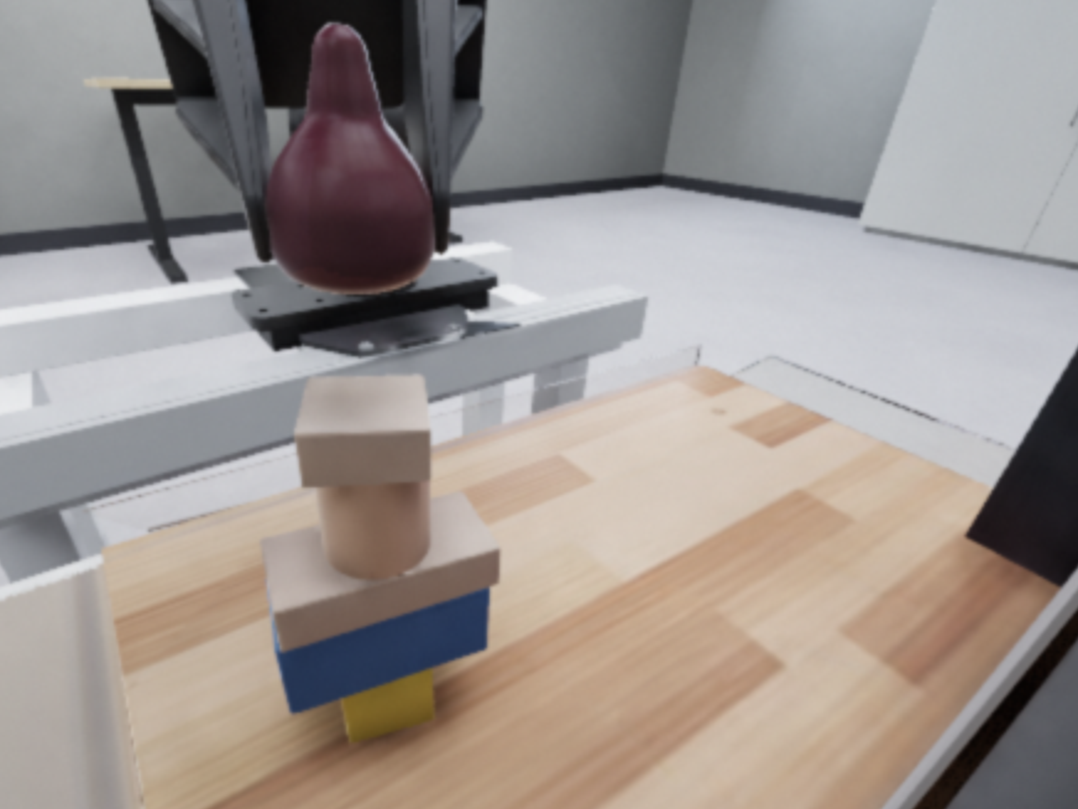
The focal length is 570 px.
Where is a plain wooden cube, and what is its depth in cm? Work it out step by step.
Location: (367, 416)
Edges: (294, 431), (429, 431)
Span in the image = 429 − 294 = 135 px
True span ≈ 2.8 cm
Depth = focal length × true span ÷ span in the image = 570 × 2.8 ÷ 135 = 11.8 cm
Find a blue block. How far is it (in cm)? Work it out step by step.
Location: (394, 639)
Edges: (279, 667), (486, 636)
Span in the image = √((486 − 279)² + (667 − 636)²) = 209 px
True span ≈ 5.8 cm
Depth = focal length × true span ÷ span in the image = 570 × 5.8 ÷ 209 = 15.8 cm
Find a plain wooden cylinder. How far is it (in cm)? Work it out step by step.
Location: (394, 538)
Edges: (321, 535), (430, 528)
Span in the image = √((430 − 321)² + (535 − 528)²) = 109 px
True span ≈ 2.7 cm
Depth = focal length × true span ÷ span in the image = 570 × 2.7 ÷ 109 = 14.1 cm
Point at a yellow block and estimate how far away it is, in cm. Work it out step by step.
Location: (389, 701)
Edges: (343, 719), (432, 694)
Span in the image = √((432 − 343)² + (719 − 694)²) = 92 px
True span ≈ 2.7 cm
Depth = focal length × true span ÷ span in the image = 570 × 2.7 ÷ 92 = 16.7 cm
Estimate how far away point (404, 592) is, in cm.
14.5
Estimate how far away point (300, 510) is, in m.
0.270
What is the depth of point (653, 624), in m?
0.215
